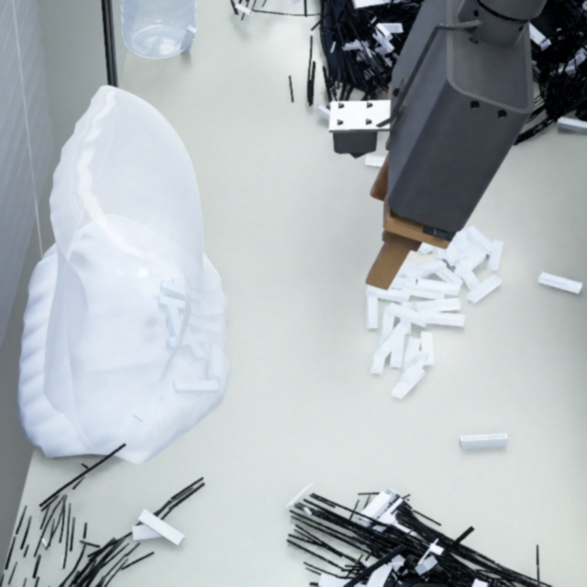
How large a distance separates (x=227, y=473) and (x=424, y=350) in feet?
0.58

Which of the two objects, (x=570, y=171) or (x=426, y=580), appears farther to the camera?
(x=570, y=171)

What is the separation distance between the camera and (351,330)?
128.8cm

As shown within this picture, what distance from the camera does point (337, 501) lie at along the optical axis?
116.0 cm

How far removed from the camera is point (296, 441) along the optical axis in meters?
1.20

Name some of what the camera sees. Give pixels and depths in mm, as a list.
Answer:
- white connector [494,438]: 1193 mm

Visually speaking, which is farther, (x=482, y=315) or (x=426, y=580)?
(x=482, y=315)

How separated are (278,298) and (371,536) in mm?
249

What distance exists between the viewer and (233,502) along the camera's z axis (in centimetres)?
116.0

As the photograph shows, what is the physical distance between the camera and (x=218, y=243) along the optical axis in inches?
53.73

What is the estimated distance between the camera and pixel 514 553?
1.13 metres

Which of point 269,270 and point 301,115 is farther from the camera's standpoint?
point 301,115

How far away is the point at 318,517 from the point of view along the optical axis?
114.3 cm

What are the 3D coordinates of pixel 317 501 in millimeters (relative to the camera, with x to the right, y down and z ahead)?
(15, 132, 1160)

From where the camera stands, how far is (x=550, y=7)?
1557 millimetres

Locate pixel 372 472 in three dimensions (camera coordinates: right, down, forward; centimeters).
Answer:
(5.1, 11.6, 118.0)

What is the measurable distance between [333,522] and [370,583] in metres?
0.07

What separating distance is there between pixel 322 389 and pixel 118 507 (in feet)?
0.56
